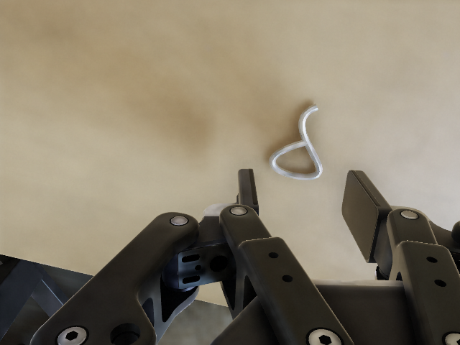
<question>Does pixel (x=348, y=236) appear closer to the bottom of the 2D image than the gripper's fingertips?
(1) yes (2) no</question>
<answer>(1)</answer>
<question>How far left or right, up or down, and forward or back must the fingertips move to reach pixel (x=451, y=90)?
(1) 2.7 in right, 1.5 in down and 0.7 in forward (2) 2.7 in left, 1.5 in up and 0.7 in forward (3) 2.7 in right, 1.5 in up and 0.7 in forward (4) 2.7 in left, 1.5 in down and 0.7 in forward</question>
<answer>(3)</answer>
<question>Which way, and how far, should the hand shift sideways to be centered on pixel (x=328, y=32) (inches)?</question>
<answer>0.5 in right</answer>
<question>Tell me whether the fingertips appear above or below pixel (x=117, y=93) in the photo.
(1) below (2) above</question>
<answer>(1)</answer>
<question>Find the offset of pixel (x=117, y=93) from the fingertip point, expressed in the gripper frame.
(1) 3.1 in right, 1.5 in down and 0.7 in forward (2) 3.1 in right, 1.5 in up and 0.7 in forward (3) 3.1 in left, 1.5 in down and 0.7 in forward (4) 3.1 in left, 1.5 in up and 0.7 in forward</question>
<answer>(4)</answer>
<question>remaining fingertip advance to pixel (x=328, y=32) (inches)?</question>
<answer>0.7 in</answer>
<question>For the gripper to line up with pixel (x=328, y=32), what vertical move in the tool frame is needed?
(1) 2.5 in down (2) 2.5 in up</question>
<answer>(2)</answer>
